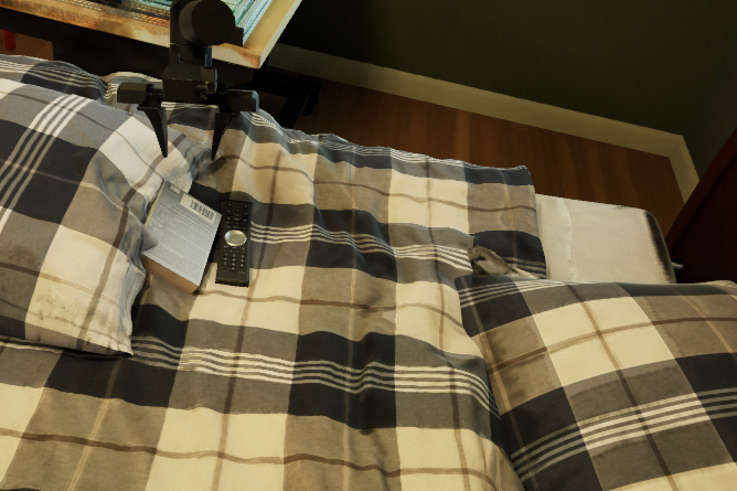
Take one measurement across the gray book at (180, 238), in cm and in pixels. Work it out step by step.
Real span ≈ 10.4 cm
Edge pixels: (145, 221), (208, 253)
Span in pixels = √((208 - 145)² + (253 - 221)²) = 71 px
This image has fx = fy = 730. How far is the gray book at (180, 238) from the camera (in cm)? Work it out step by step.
Depth = focal length · real span / span in pixels = 730 · 10.4 / 71 = 106.9 cm
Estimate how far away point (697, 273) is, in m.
1.55
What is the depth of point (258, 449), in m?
0.85
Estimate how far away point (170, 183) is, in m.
1.15
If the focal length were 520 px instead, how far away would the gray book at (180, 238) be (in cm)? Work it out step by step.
Depth = focal length · real span / span in pixels = 520 · 10.4 / 71 = 76.2 cm
